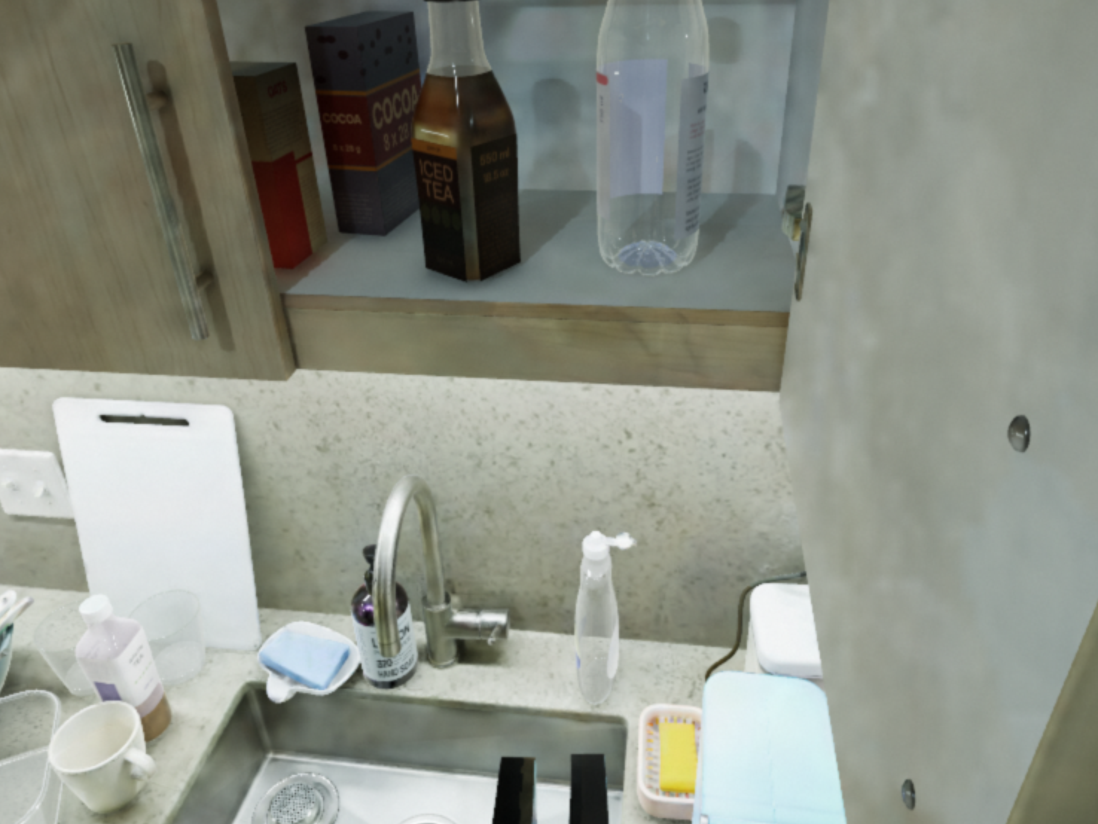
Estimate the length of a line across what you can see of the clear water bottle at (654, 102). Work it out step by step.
Actual span ≈ 7.9 cm
Edges: (596, 102), (706, 102)
Span in the image = 706 - 596 = 110 px
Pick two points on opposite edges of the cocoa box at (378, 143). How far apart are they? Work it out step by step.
Actual span ≈ 18.2 cm
Edges: (357, 13), (393, 228)
Span in the image = sqrt((393 - 357)^2 + (228 - 13)^2) = 218 px
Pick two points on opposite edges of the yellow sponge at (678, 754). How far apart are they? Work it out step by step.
Actual span ≈ 8.5 cm
Edges: (678, 722), (678, 792)
Span in the image = 792 - 722 = 70 px
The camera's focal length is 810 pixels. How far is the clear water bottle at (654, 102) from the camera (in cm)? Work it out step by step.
Distance = focal length * actual span / span in the image = 810 * 7.9 / 110 = 58.2 cm
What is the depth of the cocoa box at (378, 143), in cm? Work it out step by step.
Distance = focal length * actual span / span in the image = 810 * 18.2 / 218 = 67.6 cm
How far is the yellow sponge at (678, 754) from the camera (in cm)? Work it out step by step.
Distance = focal length * actual span / span in the image = 810 * 8.5 / 70 = 98.4 cm
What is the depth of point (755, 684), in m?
0.73
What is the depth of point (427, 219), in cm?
62.5
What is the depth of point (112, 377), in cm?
103.7
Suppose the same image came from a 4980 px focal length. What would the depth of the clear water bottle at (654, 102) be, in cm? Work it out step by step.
Distance = focal length * actual span / span in the image = 4980 * 7.9 / 110 = 357.7 cm
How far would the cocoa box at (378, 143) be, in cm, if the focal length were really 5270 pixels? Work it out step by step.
Distance = focal length * actual span / span in the image = 5270 * 18.2 / 218 = 440.0 cm
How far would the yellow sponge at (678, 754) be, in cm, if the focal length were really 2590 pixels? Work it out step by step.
Distance = focal length * actual span / span in the image = 2590 * 8.5 / 70 = 314.5 cm
